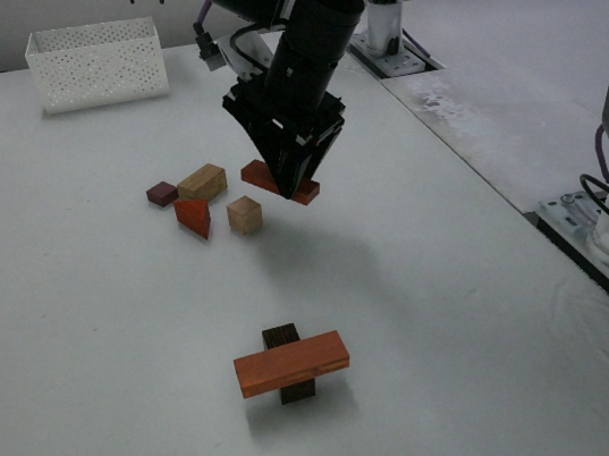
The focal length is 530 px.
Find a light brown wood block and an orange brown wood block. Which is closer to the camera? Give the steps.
Light brown wood block: at (199, 180), depth ≈ 64.8 cm
Orange brown wood block: at (314, 363), depth ≈ 41.1 cm
Comparison: 41.1 < 64.8
Closer: orange brown wood block
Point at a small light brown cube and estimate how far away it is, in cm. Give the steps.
Pixel: (240, 210)
Edge pixels: (236, 199), (253, 230)
Apparent span = √((253 - 236)² + (230 - 199)²) = 35 px
Real span ≈ 4.0 cm
Distance = focal length · real span / apparent span = 530 · 4.0 / 35 = 60.6 cm
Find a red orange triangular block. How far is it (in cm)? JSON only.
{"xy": [197, 216], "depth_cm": 59.2}
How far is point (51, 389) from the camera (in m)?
0.458
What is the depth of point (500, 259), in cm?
55.6
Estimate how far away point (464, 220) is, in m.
0.609
